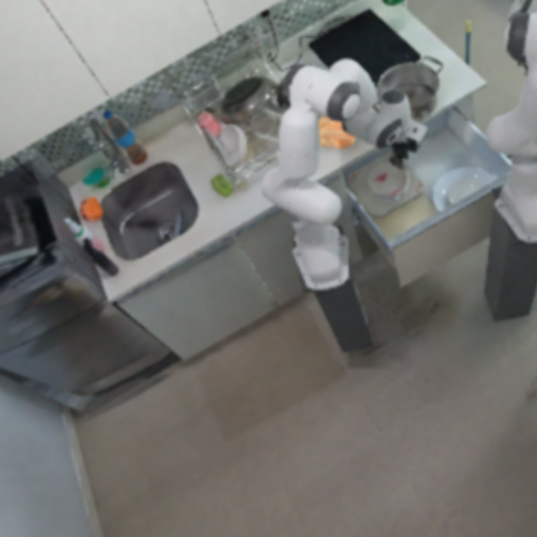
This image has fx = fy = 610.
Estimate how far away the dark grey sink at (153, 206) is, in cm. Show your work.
Real span ≈ 40.1 cm
Edges: (107, 233), (189, 187)
Apparent span = √((189 − 107)² + (233 − 187)²) = 94 px
Depth = focal length × real span / apparent span = 610 × 40.1 / 94 = 260.2 cm
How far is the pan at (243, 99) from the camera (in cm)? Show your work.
Real span ≈ 22.2 cm
Edges: (220, 104), (276, 93)
Apparent span = √((276 − 220)² + (104 − 93)²) = 57 px
Depth = focal length × real span / apparent span = 610 × 22.2 / 57 = 237.6 cm
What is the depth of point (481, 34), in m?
3.422
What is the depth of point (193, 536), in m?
2.534
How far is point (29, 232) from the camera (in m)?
2.132
